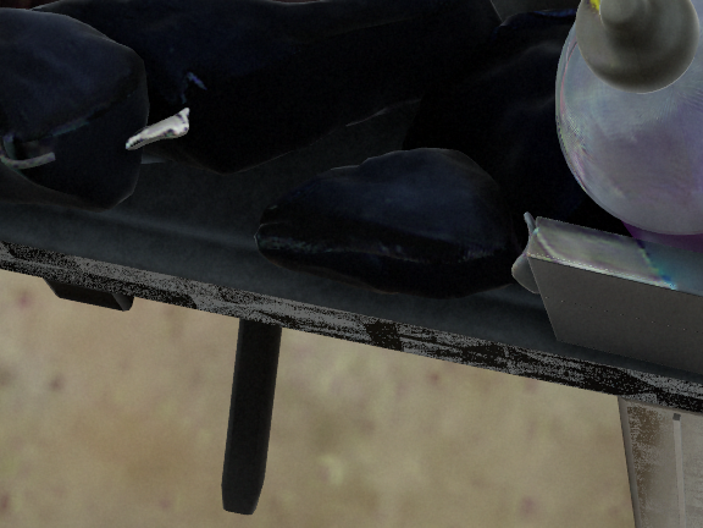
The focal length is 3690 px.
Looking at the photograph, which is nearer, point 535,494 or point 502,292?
point 502,292

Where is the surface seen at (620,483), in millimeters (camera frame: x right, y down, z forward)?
(150, 122, 2051)

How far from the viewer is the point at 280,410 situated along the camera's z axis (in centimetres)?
208.0

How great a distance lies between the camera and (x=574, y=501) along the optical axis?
6.730 feet

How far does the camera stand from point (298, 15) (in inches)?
39.16

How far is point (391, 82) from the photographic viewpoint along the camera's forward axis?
3.321ft

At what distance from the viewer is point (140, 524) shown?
2.072m

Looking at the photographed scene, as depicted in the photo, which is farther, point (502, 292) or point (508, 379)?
point (508, 379)

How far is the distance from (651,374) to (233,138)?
0.445ft

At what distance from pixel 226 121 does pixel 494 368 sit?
133mm

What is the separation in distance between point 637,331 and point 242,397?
457 millimetres

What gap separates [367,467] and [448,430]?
5.0 centimetres

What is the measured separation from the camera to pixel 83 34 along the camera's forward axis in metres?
0.974

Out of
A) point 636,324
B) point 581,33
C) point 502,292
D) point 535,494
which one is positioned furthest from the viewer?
point 535,494

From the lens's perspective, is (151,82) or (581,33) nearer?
(581,33)

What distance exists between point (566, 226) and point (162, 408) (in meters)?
1.174

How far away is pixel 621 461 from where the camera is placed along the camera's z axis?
6.739 feet

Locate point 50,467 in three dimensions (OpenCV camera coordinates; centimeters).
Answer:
(-17.0, 11.5, 208.5)

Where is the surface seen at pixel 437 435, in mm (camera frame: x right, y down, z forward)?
(48, 96, 2068)

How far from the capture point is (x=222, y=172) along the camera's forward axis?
990 millimetres

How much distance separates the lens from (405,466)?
6.776ft

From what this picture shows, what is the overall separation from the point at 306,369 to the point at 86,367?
0.415 ft

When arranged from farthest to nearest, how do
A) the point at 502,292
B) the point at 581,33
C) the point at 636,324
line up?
1. the point at 502,292
2. the point at 636,324
3. the point at 581,33
